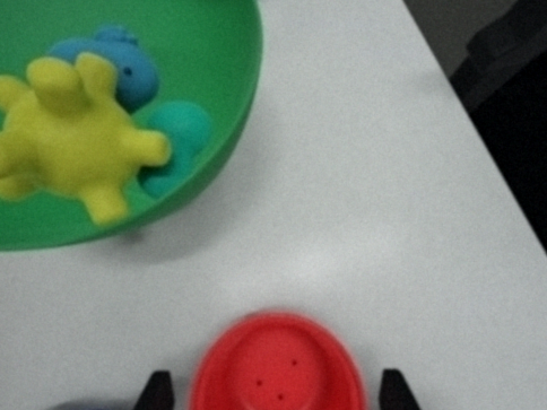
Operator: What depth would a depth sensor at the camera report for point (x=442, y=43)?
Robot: 100.3 centimeters
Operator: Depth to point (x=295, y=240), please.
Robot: 15.5 centimeters
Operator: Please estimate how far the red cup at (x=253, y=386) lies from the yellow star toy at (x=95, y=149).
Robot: 13.6 centimeters
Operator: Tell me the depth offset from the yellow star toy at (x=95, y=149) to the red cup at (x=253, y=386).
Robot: 2.8 centimeters
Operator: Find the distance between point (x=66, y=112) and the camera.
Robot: 9.6 centimeters
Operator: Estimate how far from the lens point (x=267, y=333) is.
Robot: 13.9 centimeters
